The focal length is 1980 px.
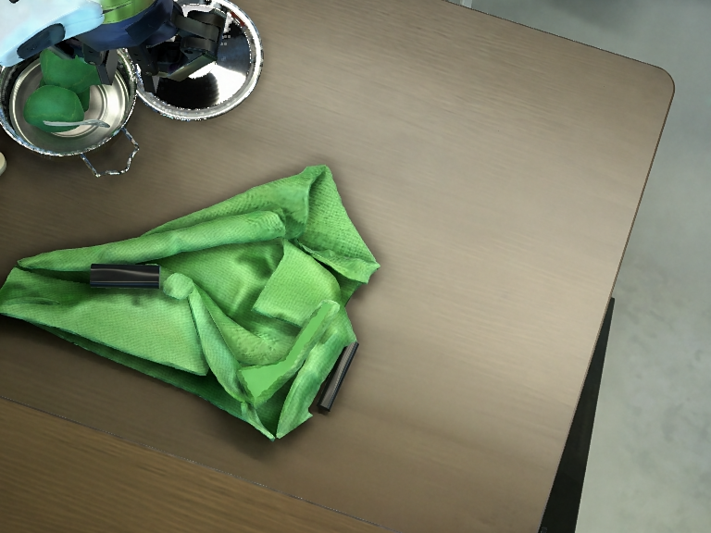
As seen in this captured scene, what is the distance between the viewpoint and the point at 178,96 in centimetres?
138.7

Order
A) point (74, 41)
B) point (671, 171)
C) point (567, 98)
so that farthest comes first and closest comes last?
1. point (671, 171)
2. point (567, 98)
3. point (74, 41)

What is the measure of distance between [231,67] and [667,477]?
83.5 centimetres

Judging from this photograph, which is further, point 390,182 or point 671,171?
point 671,171

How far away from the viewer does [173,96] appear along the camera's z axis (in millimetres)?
1387

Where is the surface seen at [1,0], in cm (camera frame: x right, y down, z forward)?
(-20.1, -15.1, 112.8)

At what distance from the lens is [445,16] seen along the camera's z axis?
55.55 inches

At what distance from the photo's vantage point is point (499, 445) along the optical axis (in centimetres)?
131.3

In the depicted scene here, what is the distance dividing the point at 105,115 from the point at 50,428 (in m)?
0.285

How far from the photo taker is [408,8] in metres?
1.412

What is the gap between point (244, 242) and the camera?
1.350 m

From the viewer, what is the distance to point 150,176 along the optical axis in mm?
1369

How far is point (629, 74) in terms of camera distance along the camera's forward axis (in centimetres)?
139.9

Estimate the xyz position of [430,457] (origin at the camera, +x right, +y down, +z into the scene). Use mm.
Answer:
(50, 126, 1310)

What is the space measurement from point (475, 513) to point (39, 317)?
315 millimetres

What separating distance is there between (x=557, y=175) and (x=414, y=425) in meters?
0.205

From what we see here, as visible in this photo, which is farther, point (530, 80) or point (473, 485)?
point (530, 80)
